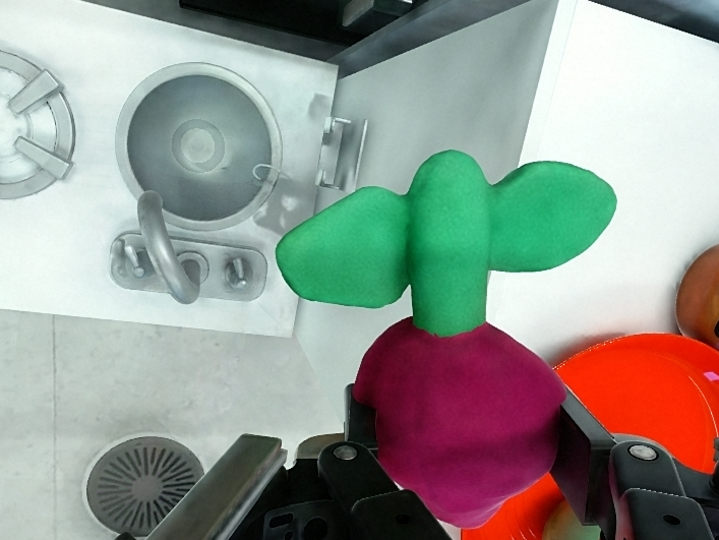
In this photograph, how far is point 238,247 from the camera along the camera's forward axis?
1.932ft

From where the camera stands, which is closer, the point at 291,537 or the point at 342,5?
the point at 291,537

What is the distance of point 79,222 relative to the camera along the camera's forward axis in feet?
1.81

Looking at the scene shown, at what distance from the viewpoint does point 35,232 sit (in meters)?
0.54

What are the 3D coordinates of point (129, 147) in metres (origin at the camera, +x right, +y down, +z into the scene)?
(-0.227, -0.120, 0.554)

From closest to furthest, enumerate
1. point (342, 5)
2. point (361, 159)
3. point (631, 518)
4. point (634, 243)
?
point (631, 518), point (634, 243), point (361, 159), point (342, 5)

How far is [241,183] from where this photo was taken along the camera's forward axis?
60.5cm

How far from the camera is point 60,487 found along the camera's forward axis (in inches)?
41.17

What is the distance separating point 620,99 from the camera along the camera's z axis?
10.47 inches

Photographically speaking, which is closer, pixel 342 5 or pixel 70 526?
pixel 342 5

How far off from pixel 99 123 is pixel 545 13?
17.28 inches

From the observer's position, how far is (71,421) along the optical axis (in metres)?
1.03

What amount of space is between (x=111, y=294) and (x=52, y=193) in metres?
0.11

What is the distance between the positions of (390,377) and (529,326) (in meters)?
0.16

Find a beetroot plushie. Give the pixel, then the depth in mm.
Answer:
(499, 429), 136 mm

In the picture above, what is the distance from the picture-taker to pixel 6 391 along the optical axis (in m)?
0.98

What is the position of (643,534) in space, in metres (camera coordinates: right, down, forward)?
(0.044, 0.041, 0.087)

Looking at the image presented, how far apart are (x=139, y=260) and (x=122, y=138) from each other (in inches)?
4.78
